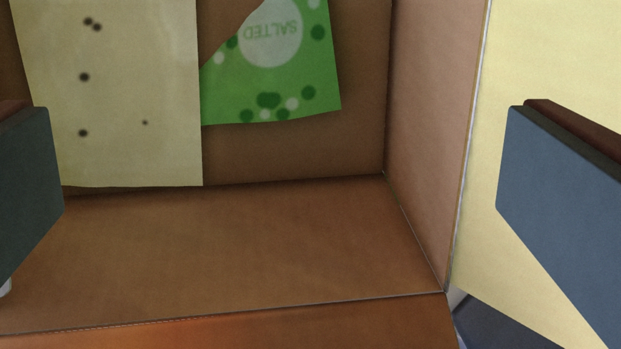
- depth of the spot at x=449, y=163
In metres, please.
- 0.244 m
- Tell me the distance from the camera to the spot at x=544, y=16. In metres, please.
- 0.187 m
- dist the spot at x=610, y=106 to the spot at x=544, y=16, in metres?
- 0.036 m
